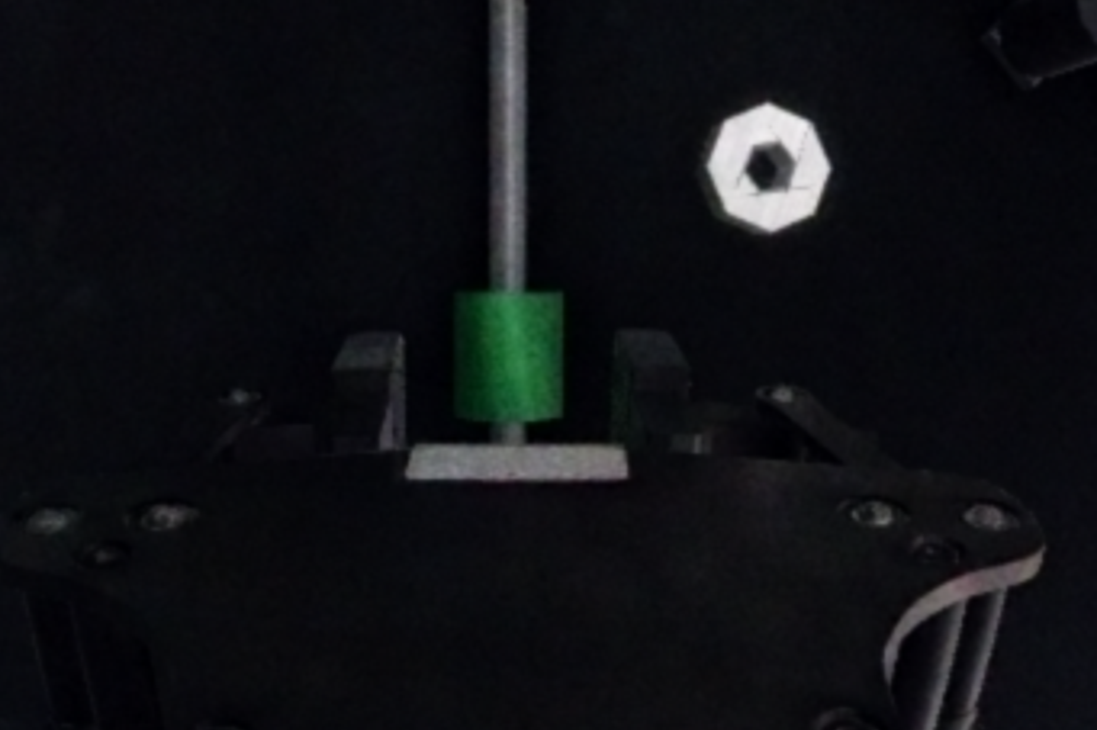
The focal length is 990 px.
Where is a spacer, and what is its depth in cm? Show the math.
Pixel: (789, 152)
Edge pixels: (704, 194), (820, 145)
Size in the image = √((820 - 704)² + (194 - 145)²) = 126 px
True size ≈ 2.4 cm
Distance from the camera = focal length × true size / size in the image = 990 × 2.4 / 126 = 18.9 cm
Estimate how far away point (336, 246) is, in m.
0.187
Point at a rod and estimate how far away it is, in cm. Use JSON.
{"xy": [513, 332], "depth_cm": 16.8}
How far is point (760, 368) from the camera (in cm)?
18.8
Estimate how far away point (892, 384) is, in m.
0.188
